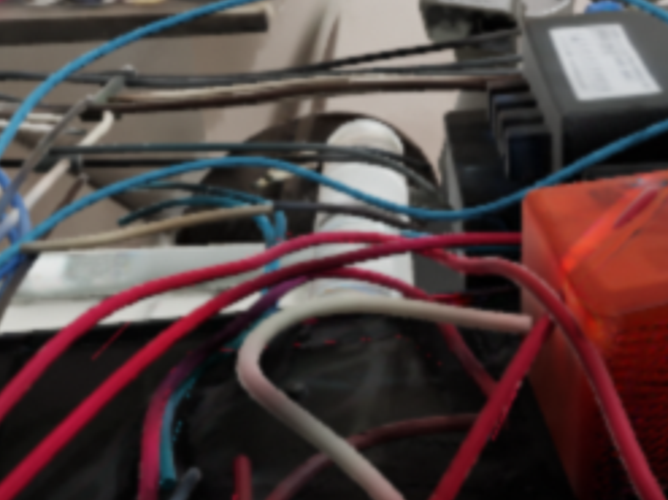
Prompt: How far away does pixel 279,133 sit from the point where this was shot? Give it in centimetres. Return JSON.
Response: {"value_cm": 150.2}

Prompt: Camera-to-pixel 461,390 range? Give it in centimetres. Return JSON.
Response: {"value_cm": 17.0}

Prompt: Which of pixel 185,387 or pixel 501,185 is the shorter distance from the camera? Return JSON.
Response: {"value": "pixel 185,387"}

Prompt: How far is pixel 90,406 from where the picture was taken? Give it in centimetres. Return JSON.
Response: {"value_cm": 15.2}

